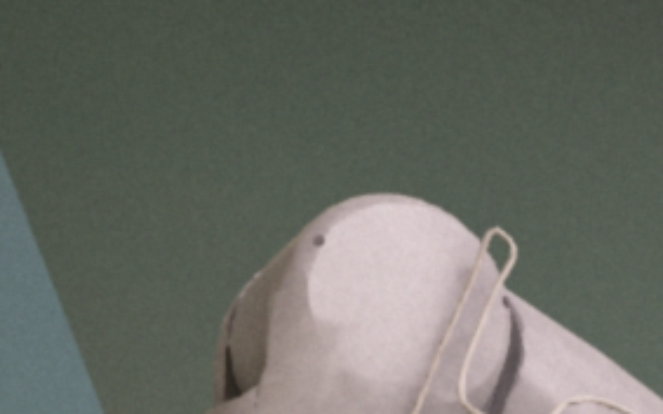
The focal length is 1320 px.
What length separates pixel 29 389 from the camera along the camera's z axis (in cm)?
123.9

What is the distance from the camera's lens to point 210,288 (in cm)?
244.6

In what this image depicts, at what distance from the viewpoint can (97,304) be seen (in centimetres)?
235.3

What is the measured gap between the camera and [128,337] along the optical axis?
90.99 inches

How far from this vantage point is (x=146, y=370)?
2.26m

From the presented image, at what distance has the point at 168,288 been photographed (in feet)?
7.95

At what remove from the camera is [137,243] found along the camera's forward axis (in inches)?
98.11
